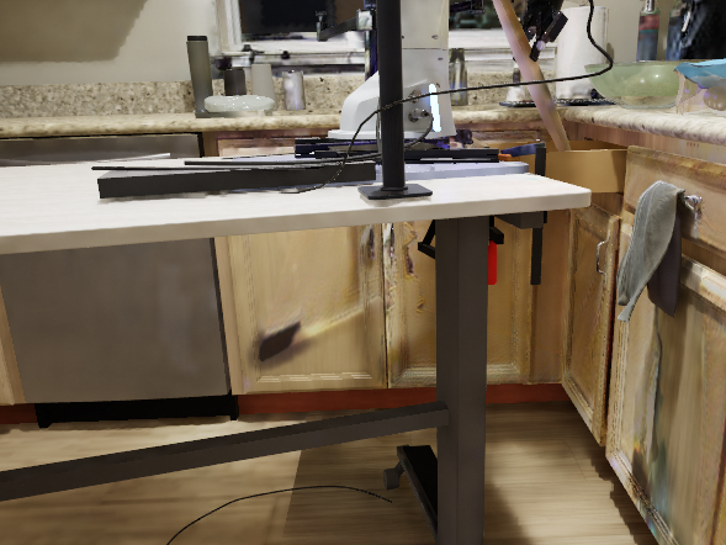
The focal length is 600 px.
depth of the long brown stick at <507, 9>
I need it in meters. Approximately 1.18 meters.
What's the camera depth reading for the spot at pixel <607, 392>? I need it in meters. Approximately 1.40 meters.
depth of the spot at pixel <265, 375>
I need it in meters. Approximately 1.79 meters.
